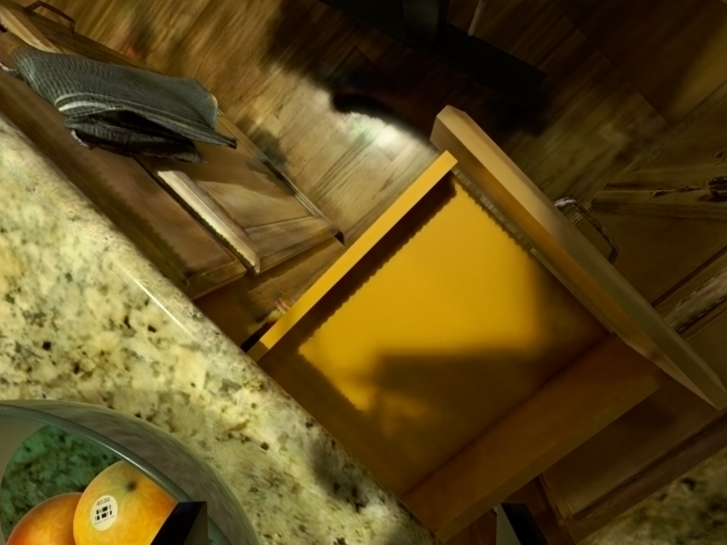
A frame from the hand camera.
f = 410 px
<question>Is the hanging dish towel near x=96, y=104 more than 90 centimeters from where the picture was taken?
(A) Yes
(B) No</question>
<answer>B</answer>
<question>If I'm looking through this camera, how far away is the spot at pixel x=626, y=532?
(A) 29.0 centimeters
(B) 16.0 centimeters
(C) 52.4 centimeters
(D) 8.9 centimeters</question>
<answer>A</answer>
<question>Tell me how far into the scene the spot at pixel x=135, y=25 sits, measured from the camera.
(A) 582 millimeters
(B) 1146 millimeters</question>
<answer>B</answer>
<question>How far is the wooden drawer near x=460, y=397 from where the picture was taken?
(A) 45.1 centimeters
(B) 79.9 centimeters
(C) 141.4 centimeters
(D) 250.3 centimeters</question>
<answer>A</answer>
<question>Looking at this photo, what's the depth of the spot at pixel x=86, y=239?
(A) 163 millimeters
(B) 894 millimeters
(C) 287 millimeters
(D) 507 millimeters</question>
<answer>C</answer>
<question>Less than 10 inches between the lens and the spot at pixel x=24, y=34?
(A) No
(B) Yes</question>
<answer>A</answer>
